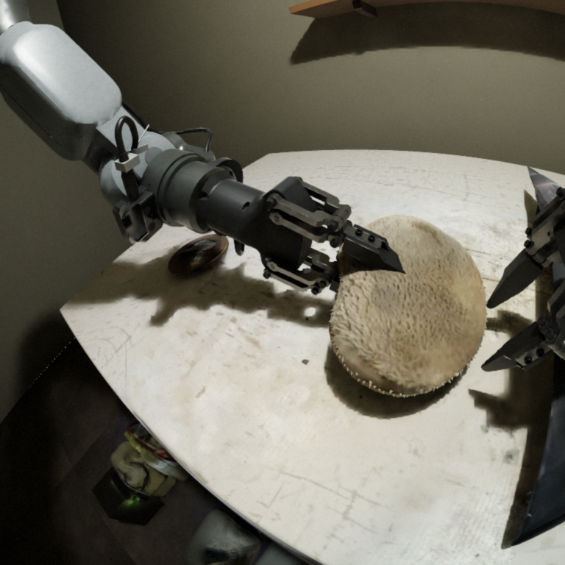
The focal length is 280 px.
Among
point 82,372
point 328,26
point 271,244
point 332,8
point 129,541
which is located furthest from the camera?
point 82,372

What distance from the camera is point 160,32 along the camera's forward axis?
0.797 meters

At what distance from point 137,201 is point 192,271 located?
0.190 meters

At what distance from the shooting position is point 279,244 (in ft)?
0.749

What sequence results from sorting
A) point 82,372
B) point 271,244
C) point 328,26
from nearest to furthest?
point 271,244, point 328,26, point 82,372

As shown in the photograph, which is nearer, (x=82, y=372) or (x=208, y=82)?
(x=208, y=82)

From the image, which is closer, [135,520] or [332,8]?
[332,8]

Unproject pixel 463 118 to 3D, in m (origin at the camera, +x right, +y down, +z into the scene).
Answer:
(0.478, -0.435, 0.551)

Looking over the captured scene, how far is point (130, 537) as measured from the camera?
66.7 centimetres

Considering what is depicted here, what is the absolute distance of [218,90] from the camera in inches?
35.68

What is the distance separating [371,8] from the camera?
0.441 meters

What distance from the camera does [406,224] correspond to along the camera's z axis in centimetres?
21.2

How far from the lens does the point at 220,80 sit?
2.857 ft

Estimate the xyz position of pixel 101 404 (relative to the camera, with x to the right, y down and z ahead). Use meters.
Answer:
(-0.988, 0.668, 1.218)

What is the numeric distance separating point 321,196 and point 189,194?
10.6 cm

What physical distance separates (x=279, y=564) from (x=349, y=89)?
1266mm

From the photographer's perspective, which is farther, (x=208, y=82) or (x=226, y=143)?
(x=226, y=143)

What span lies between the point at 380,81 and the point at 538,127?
45.2 centimetres

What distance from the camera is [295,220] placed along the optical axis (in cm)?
19.8

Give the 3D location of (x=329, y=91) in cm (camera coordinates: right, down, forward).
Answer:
(14.2, -58.1, 71.6)

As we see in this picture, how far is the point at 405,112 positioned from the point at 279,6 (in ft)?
1.677

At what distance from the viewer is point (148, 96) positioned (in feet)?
3.636

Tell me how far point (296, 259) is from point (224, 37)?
101.2 centimetres
